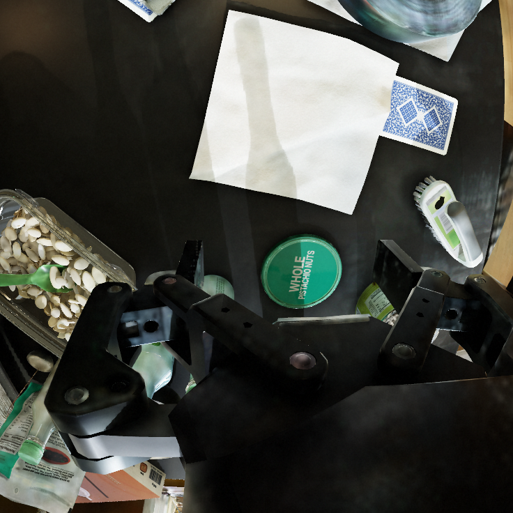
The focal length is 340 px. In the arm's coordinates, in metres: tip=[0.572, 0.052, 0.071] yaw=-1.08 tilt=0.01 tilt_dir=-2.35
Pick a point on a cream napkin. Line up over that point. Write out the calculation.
Cream napkin: pixel (314, 82)
Where the gripper would land: (263, 182)
Gap right in the picture ~ 0.047 m
Gap up in the picture ~ 0.093 m
Picture right, in the arm's axes = (cos(yaw), sin(yaw)) = (cos(-1.08), sin(-1.08)) = (0.471, -0.882)
Picture up, in the arm's axes = (-sin(yaw), cos(yaw)) = (0.882, 0.471)
Move = gap right * picture right + gap up * picture up = 0.047 * (0.471, -0.882) + 0.093 * (0.882, 0.471) = (0.104, 0.002) m
Goal = tip + move = (0.572, 0.052) + (0.104, 0.002) = (0.676, 0.054) m
Length of the move = sqrt(0.104**2 + 0.002**2) = 0.104 m
Lined up already (within 0.02 m)? 0.104 >= 0.02, so no
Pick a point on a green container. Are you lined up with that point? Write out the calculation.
Green container: pixel (308, 283)
Where the gripper would land: (263, 182)
Gap right in the picture ~ 0.053 m
Gap up in the picture ~ -0.111 m
Picture right, in the arm's axes = (cos(yaw), sin(yaw)) = (cos(-1.08), sin(-1.08)) = (0.471, -0.882)
Picture up, in the arm's axes = (-sin(yaw), cos(yaw)) = (0.882, 0.471)
Move = gap right * picture right + gap up * picture up = 0.053 * (0.471, -0.882) + (-0.111) * (0.882, 0.471) = (-0.073, -0.099) m
Goal = tip + move = (0.572, 0.052) + (-0.073, -0.099) = (0.499, -0.047) m
Length of the move = sqrt((-0.073)**2 + (-0.099)**2) = 0.123 m
Lined up (within 0.02 m)? 0.123 >= 0.02, so no
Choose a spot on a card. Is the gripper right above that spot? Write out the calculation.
Card: pixel (427, 106)
Where the gripper would land: (263, 182)
Gap right in the picture ~ 0.170 m
Gap up in the picture ~ 0.081 m
Picture right, in the arm's axes = (cos(yaw), sin(yaw)) = (cos(-1.08), sin(-1.08)) = (0.471, -0.882)
Picture up, in the arm's axes = (-sin(yaw), cos(yaw)) = (0.882, 0.471)
Move = gap right * picture right + gap up * picture up = 0.170 * (0.471, -0.882) + 0.081 * (0.882, 0.471) = (0.152, -0.112) m
Goal = tip + move = (0.572, 0.052) + (0.152, -0.112) = (0.724, -0.060) m
Length of the move = sqrt(0.152**2 + (-0.112)**2) = 0.189 m
Lined up (within 0.02 m)? 0.189 >= 0.02, so no
